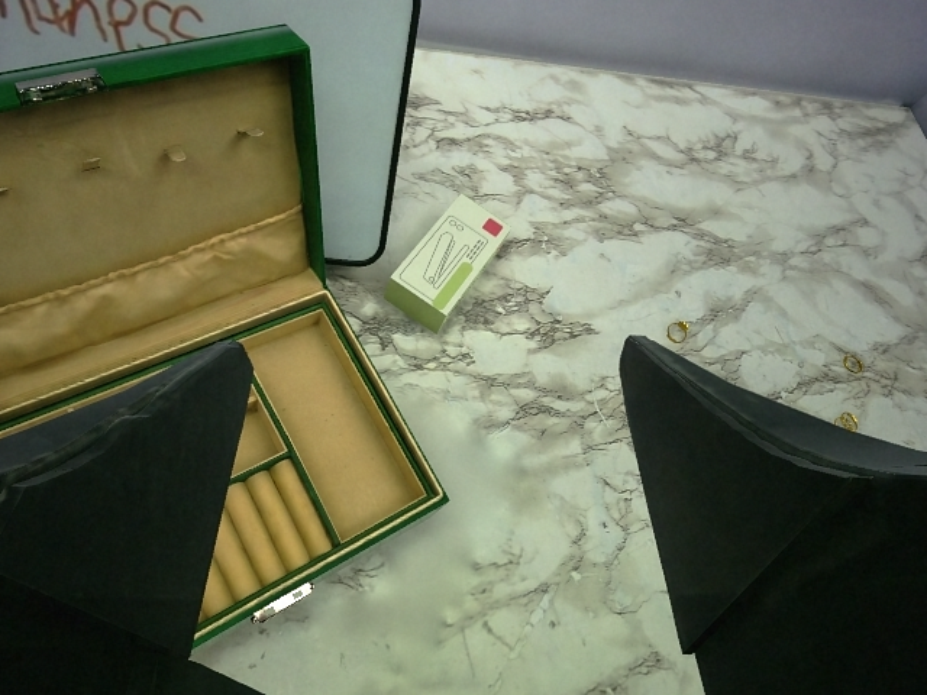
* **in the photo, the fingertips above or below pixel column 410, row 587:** above
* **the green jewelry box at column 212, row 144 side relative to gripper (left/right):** left
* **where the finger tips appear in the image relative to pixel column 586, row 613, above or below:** above
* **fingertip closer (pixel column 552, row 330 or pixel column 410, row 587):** pixel column 410, row 587
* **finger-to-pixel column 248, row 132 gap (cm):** 26
